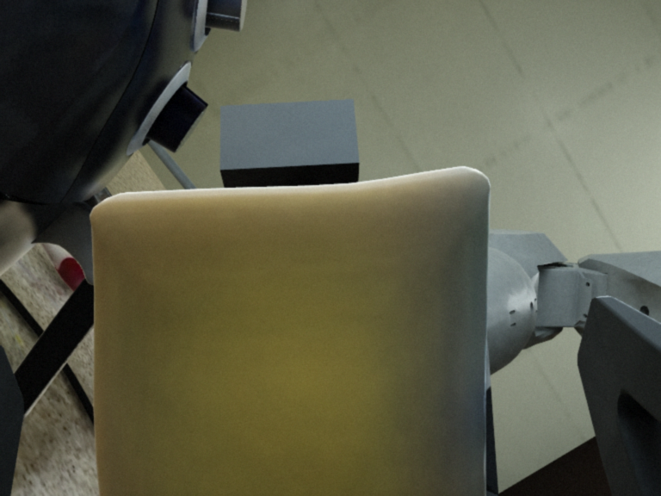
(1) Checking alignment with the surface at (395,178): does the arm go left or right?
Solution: Relative to the end effector, the surface at (395,178) falls on the right.
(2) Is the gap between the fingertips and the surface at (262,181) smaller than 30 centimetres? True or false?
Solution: true
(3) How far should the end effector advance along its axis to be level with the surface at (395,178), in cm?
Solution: The approach depth from the fingertips to the surface at (395,178) is about 2.8 centimetres.
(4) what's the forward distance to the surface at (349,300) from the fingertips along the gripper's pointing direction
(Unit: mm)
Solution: Along the gripper's pointing direction, the surface at (349,300) lies ahead of the fingertips by 11 millimetres.
